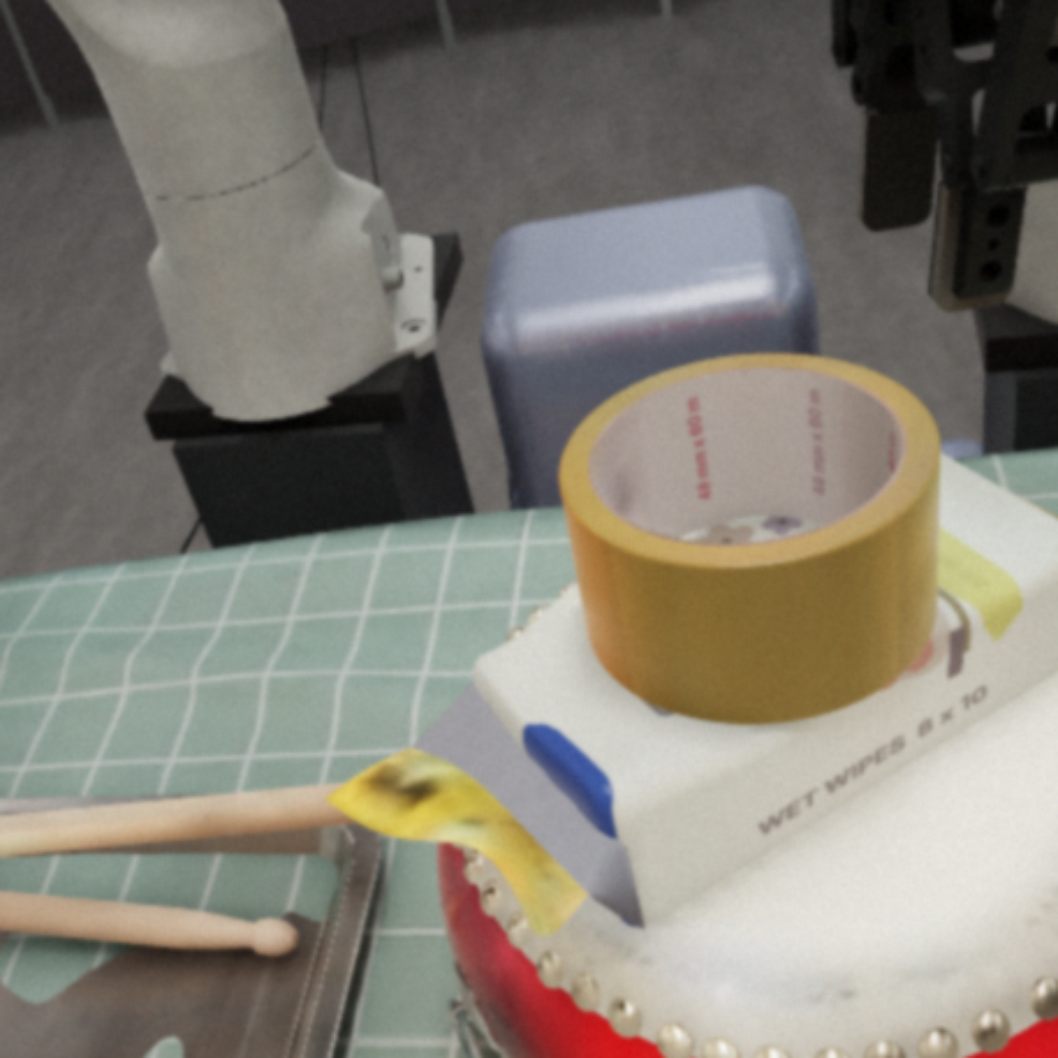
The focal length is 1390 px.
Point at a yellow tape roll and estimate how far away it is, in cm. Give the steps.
Position in the image: (841, 640)
Endpoints: (570, 539), (939, 539)
Apparent size = 939 - 570 = 369 px
Real size ≈ 9.1 cm
Distance = focal length · real size / apparent size = 1390 · 9.1 / 369 = 34.3 cm
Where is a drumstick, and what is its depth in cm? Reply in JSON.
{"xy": [61, 908], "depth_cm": 56.6}
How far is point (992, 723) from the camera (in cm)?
39.9
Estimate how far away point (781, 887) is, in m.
0.375
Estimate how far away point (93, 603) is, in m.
0.756
